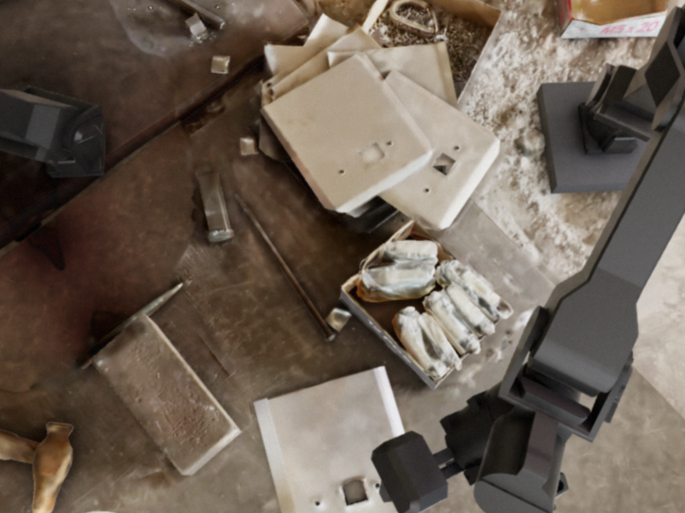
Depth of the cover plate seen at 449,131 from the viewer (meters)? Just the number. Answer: 0.902
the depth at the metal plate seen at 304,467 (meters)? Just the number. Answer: 0.830
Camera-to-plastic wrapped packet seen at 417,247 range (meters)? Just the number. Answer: 0.843
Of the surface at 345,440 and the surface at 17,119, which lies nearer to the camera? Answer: surface at 17,119
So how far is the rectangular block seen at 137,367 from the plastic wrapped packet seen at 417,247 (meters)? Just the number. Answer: 0.317
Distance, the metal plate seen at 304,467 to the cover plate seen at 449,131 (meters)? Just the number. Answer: 0.413
